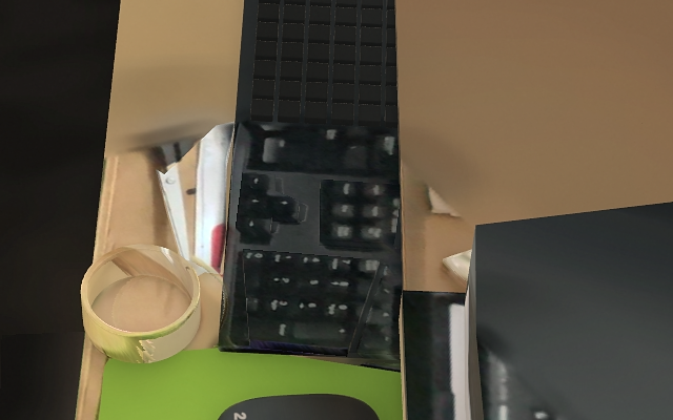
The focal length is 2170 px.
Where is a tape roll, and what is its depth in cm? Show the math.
Pixel: (177, 266)
Endpoints: (140, 244), (140, 363)
Size in pixels = 363 - 244 = 119 px
Physical size ≈ 8.2 cm
Depth = focal length * physical size / size in pixels = 2170 * 8.2 / 119 = 149.5 cm
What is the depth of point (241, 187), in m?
1.49
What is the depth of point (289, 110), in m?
1.53
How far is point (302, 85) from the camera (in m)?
1.56
